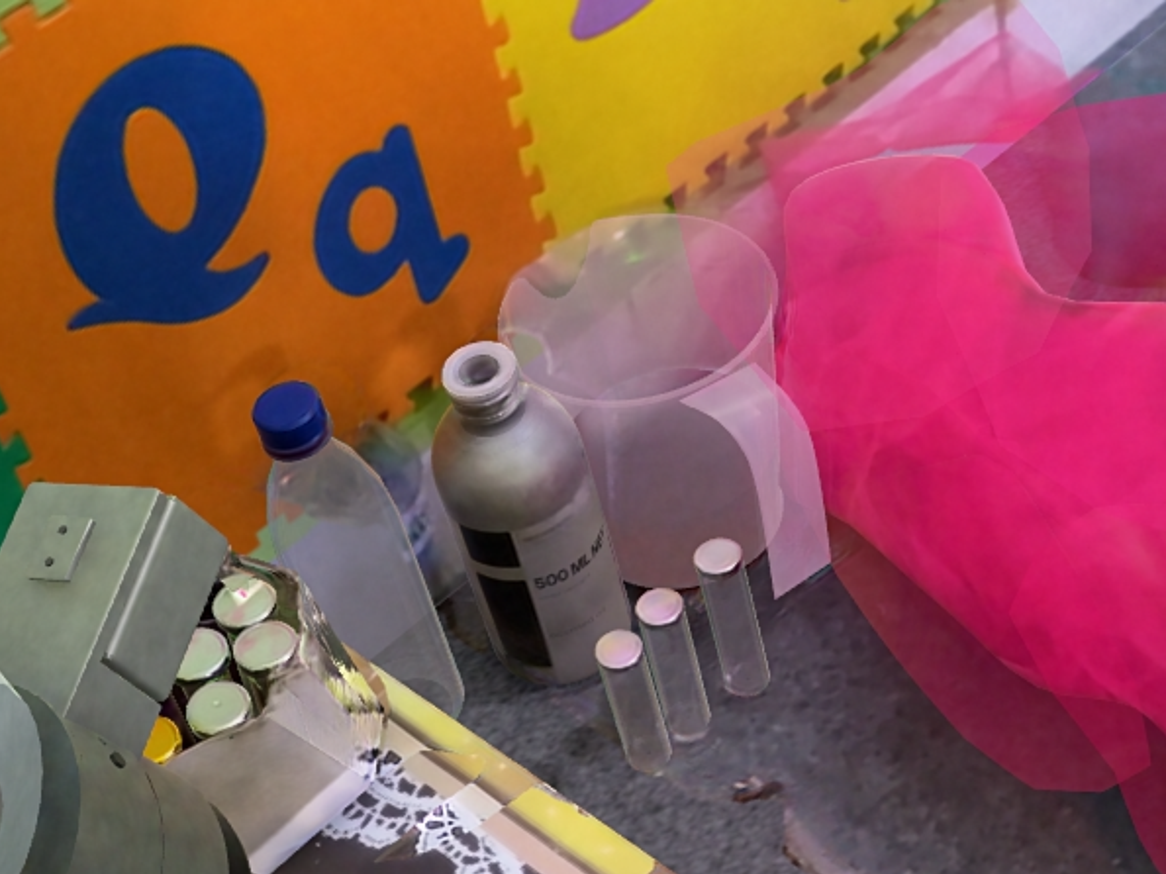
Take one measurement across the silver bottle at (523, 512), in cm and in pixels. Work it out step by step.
Actual size: about 7.1 cm
Opposite edges: (452, 536), (595, 488)
Size in pixels = sqrt((595 - 452)^2 + (536 - 488)^2) = 151 px
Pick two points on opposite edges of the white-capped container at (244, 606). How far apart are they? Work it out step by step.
Actual size: about 2.2 cm
Opposite edges: (217, 624), (272, 588)
Size in pixels = sqrt((272 - 217)^2 + (624 - 588)^2) = 66 px
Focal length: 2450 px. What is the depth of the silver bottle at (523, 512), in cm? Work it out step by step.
Depth = focal length * actual size / size in pixels = 2450 * 7.1 / 151 = 115.2 cm
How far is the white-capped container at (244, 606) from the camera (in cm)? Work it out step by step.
Depth = focal length * actual size / size in pixels = 2450 * 2.2 / 66 = 81.7 cm
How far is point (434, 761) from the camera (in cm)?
87.7
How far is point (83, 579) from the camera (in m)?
0.538
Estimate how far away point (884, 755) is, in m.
1.149
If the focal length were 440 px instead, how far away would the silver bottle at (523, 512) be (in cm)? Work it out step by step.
Depth = focal length * actual size / size in pixels = 440 * 7.1 / 151 = 20.7 cm
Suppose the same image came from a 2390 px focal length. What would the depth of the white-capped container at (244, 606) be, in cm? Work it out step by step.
Depth = focal length * actual size / size in pixels = 2390 * 2.2 / 66 = 79.7 cm
